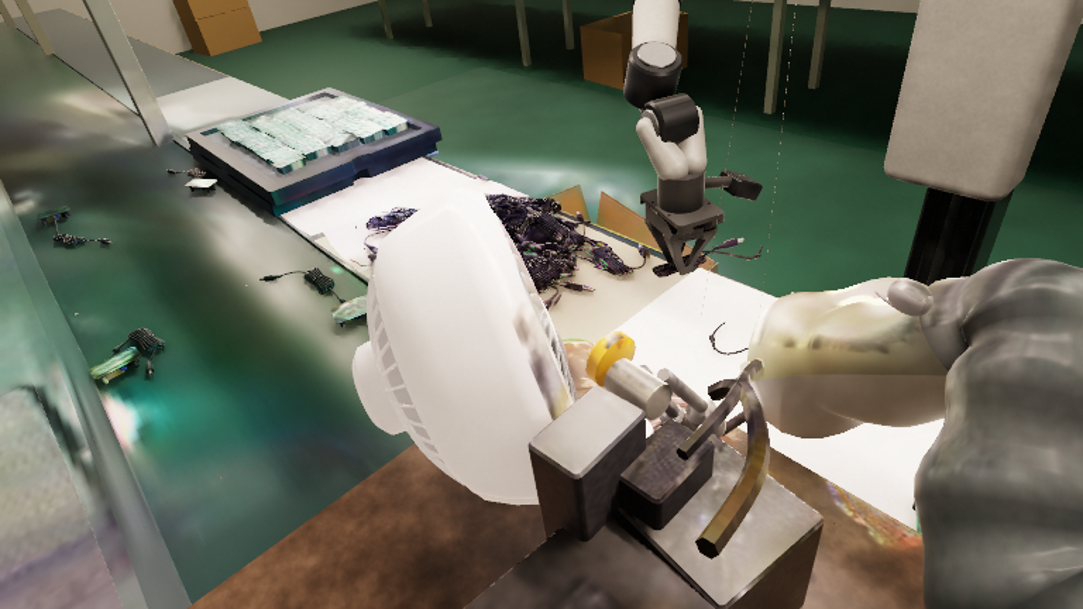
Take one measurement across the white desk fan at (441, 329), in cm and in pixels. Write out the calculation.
Actual size ≈ 22.1 cm
Endpoints: (393, 231), (527, 504)
Size in pixels = √((527 - 393)² + (504 - 231)²) = 304 px
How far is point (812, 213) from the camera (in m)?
2.468
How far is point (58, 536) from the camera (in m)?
0.682
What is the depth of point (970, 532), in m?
0.293
